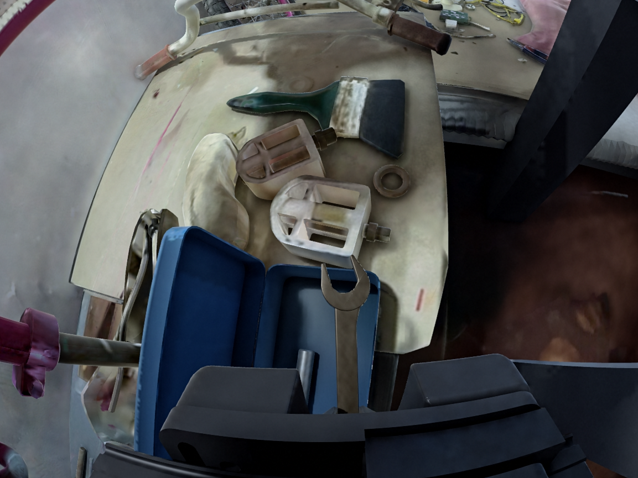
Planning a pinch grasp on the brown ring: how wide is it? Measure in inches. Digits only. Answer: 1.4
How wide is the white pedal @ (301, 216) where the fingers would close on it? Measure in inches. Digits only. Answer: 2.8
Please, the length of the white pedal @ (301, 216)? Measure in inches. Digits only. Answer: 4.1
